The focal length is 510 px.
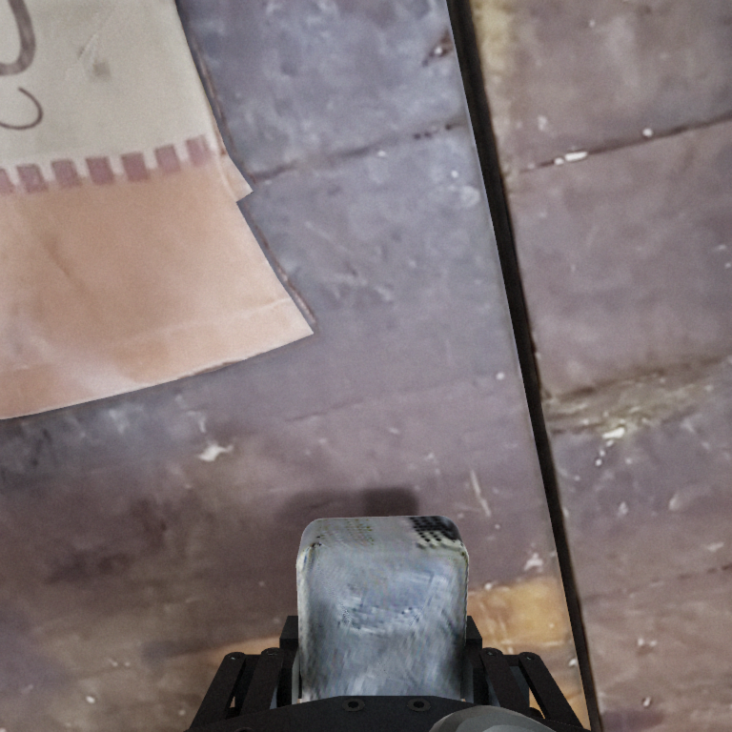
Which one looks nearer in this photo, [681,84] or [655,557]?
[681,84]

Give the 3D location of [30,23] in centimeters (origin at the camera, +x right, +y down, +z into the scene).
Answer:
(-10.9, -11.1, 16.5)

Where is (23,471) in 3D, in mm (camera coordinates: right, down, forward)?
(-134, 41, 199)

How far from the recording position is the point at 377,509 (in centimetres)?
20.2

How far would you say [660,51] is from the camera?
172 millimetres

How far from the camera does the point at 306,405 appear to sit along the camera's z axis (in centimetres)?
19.4

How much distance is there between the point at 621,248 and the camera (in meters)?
0.18

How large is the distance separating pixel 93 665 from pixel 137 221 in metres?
0.18

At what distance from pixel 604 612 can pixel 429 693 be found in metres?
0.10

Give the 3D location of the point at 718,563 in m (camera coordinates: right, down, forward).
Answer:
(0.143, 0.080, 0.206)

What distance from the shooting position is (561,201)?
0.18 meters

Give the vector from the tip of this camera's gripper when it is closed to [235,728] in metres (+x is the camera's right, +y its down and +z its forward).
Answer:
(-0.032, -0.016, -0.063)

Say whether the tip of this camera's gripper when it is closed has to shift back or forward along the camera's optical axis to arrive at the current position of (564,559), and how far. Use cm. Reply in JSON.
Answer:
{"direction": "forward", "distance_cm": 4.3}

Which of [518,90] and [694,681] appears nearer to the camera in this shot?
[518,90]

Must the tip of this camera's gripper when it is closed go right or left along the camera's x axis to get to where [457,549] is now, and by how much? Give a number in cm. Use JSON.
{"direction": "right", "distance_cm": 2.2}

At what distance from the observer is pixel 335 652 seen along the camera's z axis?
5.97 inches

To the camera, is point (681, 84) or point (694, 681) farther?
point (694, 681)

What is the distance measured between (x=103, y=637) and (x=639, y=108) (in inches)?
11.40

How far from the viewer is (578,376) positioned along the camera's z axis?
19.2 centimetres

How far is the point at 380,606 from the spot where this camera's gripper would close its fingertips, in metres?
0.03

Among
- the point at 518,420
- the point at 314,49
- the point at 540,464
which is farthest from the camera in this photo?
the point at 540,464

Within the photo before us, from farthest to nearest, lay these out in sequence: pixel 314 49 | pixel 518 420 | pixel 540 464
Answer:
pixel 540 464 > pixel 518 420 > pixel 314 49

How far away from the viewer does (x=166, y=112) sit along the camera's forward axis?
17.1 centimetres

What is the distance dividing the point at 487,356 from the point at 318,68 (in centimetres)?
11.6

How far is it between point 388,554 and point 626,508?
111 millimetres

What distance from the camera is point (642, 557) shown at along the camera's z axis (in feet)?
0.67

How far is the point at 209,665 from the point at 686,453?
0.701 feet
